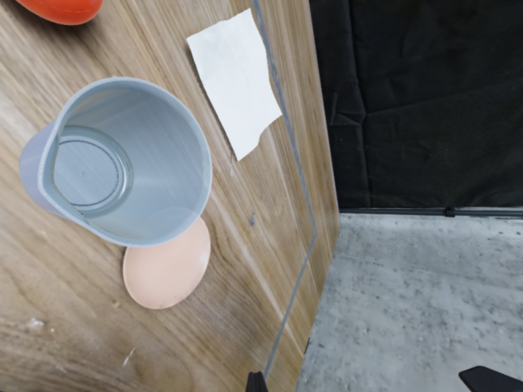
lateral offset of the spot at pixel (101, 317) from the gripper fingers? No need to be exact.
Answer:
left 12 centimeters
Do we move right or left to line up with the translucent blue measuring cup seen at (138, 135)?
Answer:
left
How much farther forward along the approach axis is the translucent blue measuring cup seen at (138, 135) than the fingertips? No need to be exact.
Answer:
about 6 centimeters
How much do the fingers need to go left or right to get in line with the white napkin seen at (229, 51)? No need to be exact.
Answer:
left 2 centimeters
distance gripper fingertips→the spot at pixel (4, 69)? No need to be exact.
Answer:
about 22 centimeters
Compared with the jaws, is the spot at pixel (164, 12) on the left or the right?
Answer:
left
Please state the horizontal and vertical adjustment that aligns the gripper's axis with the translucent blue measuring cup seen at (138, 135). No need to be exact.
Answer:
left 8 centimeters / up 13 centimeters
